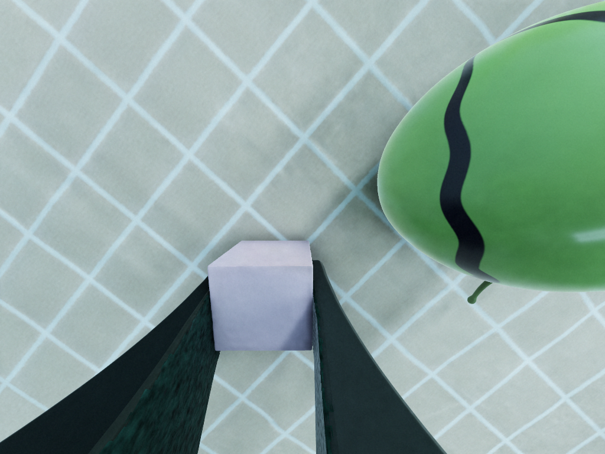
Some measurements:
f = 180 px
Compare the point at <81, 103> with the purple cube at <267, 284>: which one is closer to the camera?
I'd say the purple cube at <267, 284>.
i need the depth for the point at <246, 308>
The point at <246, 308> sits about 0.069 m away.
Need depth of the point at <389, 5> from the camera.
Approximately 0.088 m.
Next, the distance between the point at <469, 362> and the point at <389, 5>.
They're about 0.203 m apart.
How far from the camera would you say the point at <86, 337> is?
It's about 0.112 m away.
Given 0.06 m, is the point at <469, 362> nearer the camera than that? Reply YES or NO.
NO.
